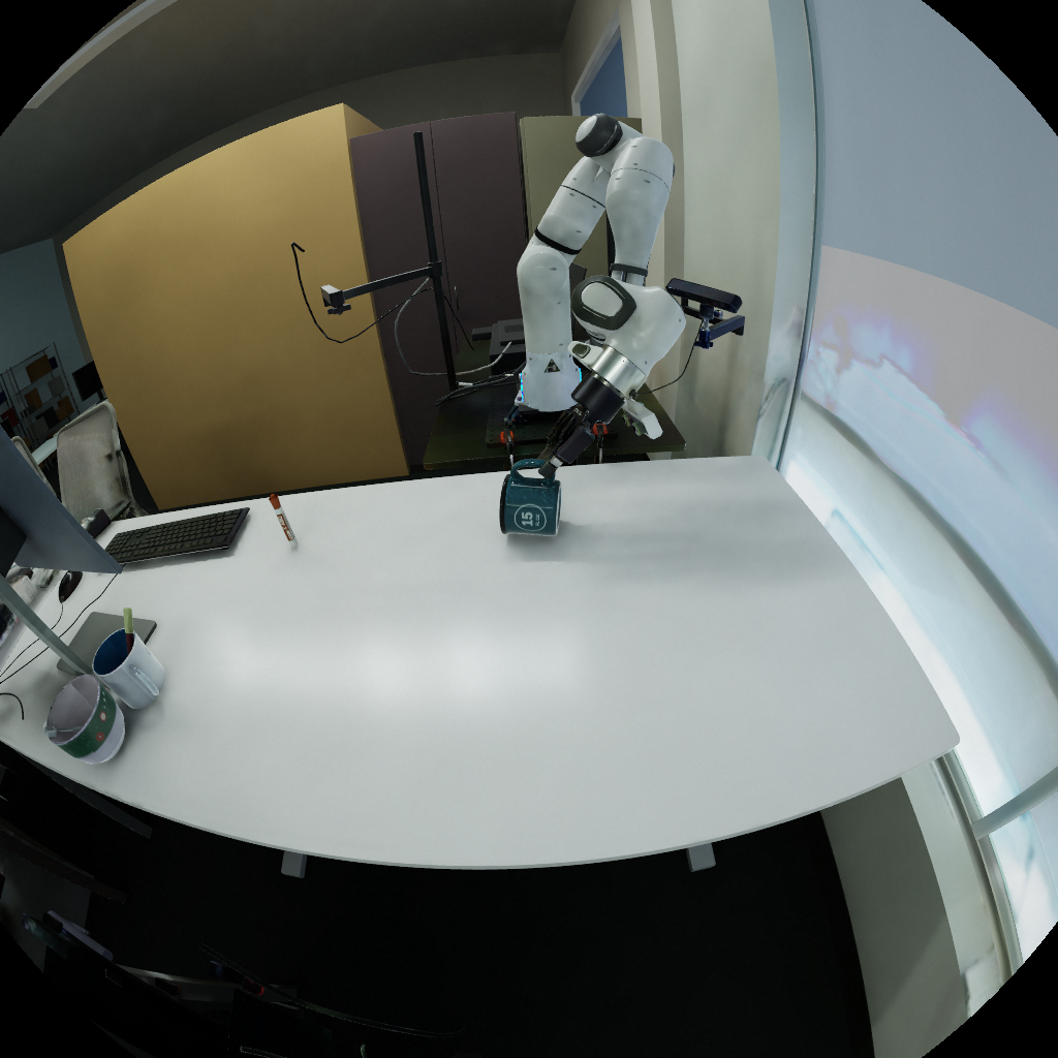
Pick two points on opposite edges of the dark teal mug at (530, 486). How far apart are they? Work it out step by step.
Real size ≈ 12.4 cm
Edge pixels: (528, 533), (532, 458)
Size in the image = √((532 - 528)² + (533 - 458)²) = 75 px
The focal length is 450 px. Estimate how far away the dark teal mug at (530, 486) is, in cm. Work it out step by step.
Distance from the camera = focal length · real size / size in the image = 450 · 12.4 / 75 = 74.4 cm
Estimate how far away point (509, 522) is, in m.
0.739
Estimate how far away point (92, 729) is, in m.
0.384
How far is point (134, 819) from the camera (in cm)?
89.7
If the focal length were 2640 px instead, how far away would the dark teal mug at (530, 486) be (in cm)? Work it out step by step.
Distance from the camera = focal length · real size / size in the image = 2640 · 12.4 / 75 = 436.5 cm
